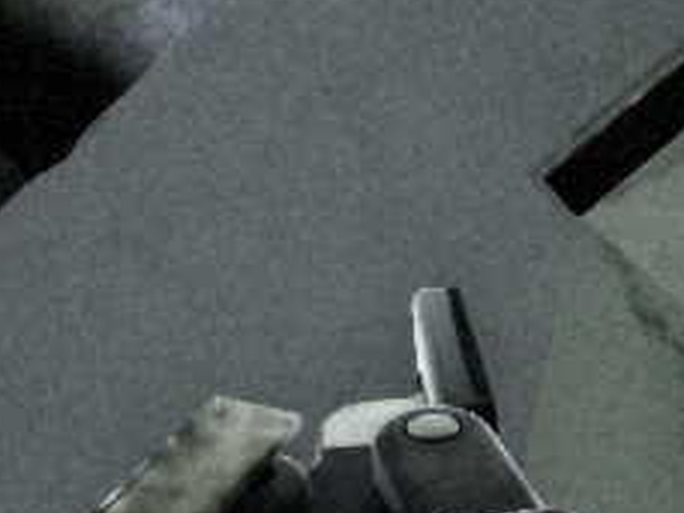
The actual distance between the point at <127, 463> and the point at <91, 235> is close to 3.9 cm.
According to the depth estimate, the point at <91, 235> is 21.8 cm from the camera.
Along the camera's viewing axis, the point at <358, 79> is 22.2 cm out.
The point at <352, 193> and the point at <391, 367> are 3.1 cm apart.
